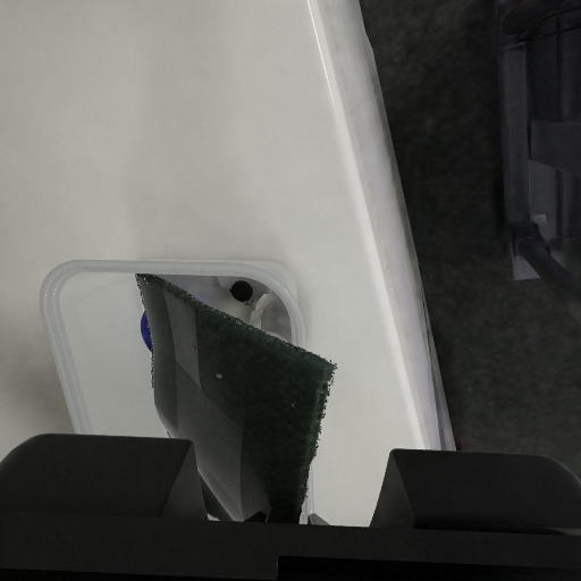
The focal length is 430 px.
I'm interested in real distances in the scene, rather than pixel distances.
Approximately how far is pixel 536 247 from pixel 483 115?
0.32 m

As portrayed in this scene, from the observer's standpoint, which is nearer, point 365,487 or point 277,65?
point 277,65

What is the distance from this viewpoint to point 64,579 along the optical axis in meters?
0.03

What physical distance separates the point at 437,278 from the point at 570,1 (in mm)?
607

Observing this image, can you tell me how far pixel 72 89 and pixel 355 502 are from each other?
0.872ft

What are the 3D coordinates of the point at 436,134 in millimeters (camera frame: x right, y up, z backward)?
(334, 357, -980)

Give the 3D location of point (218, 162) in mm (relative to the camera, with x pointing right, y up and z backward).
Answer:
(-33, 59, -197)

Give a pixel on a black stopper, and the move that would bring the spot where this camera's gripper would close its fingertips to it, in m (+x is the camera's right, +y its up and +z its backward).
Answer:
(241, 292), offset (-0.022, 0.079, -0.059)

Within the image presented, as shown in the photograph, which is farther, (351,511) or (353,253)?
(351,511)

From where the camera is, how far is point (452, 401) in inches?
47.99

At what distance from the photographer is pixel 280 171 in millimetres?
192

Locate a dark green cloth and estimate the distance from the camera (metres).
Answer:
[262,415], 0.140 metres

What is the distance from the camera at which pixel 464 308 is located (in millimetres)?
1112

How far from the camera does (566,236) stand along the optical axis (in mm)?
912

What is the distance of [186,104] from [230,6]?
43 millimetres

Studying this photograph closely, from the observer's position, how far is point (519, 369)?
113.9 cm

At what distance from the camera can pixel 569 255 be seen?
3.312 ft

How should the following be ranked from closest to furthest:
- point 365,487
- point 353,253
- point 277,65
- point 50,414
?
point 277,65 < point 353,253 < point 365,487 < point 50,414

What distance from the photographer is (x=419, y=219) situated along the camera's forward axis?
41.62 inches
